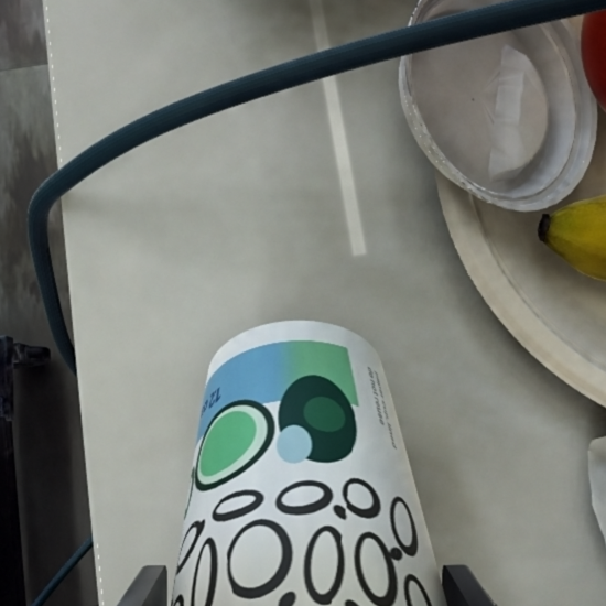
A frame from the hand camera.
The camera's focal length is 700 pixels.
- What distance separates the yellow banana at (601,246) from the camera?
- 253 mm
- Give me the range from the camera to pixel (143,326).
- 278 mm
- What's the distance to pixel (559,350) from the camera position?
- 251 mm
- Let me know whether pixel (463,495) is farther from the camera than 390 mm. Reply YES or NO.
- NO
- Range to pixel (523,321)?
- 253 mm
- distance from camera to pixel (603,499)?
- 257 mm
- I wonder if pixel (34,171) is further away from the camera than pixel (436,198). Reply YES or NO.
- YES
